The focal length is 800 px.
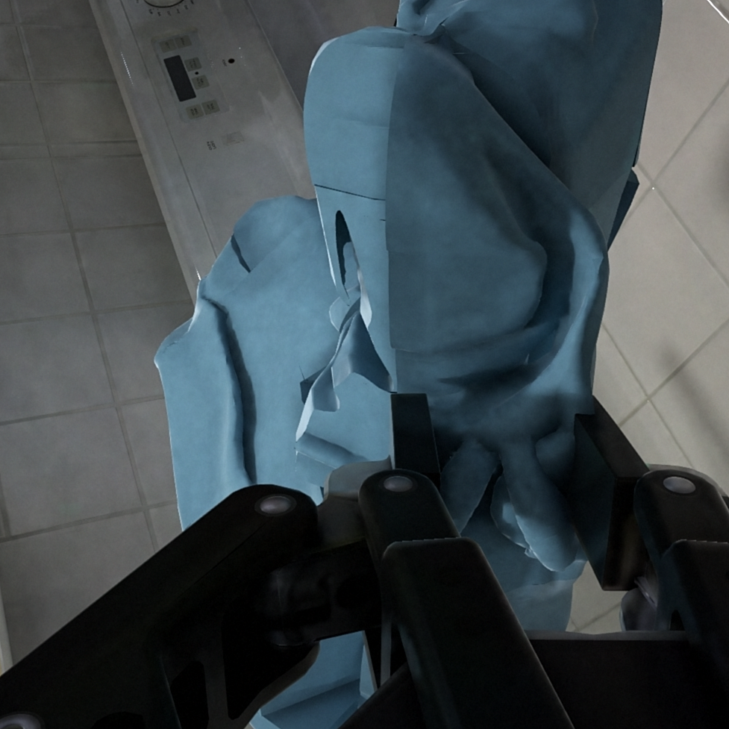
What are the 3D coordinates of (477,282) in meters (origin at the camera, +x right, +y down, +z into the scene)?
(0.021, -0.015, 0.147)

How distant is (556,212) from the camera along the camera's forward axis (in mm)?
145

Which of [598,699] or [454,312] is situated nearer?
[598,699]

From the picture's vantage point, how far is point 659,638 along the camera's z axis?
94mm

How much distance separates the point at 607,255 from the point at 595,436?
0.03 m

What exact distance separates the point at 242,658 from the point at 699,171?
50.9 cm

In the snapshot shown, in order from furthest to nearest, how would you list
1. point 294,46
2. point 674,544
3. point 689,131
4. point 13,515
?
point 294,46, point 13,515, point 689,131, point 674,544

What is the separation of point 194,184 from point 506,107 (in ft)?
2.28

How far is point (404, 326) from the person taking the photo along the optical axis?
15.4 centimetres

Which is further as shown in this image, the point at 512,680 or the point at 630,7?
the point at 630,7

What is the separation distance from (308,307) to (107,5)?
84.2 cm

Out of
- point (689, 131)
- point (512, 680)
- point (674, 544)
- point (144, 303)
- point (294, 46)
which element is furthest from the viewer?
point (294, 46)

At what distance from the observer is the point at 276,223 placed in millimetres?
268

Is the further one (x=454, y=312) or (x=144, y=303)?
(x=144, y=303)

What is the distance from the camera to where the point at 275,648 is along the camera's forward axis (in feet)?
0.39

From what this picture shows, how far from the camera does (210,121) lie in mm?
842

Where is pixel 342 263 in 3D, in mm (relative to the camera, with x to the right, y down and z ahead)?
(-5, -24, 193)

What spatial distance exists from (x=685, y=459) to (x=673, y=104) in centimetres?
24.9

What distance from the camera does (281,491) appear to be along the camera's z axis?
0.12 metres

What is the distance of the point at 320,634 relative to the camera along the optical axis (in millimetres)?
117

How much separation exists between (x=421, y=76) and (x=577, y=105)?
0.03 meters

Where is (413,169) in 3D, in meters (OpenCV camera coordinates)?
(0.008, -0.032, 0.131)

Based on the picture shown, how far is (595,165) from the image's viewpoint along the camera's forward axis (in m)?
0.16
